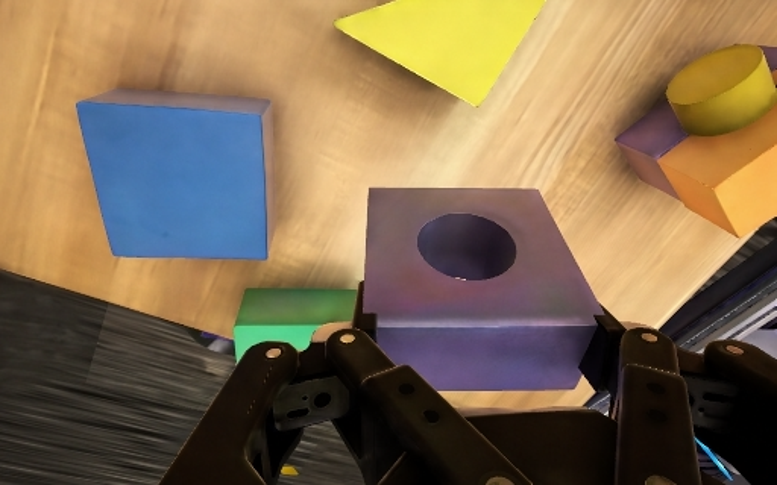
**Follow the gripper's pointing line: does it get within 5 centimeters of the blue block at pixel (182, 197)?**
No.

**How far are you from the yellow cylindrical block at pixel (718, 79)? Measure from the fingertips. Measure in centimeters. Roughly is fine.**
16 centimeters.

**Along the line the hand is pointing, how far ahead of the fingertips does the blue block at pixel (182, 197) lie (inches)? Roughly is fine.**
2 inches.

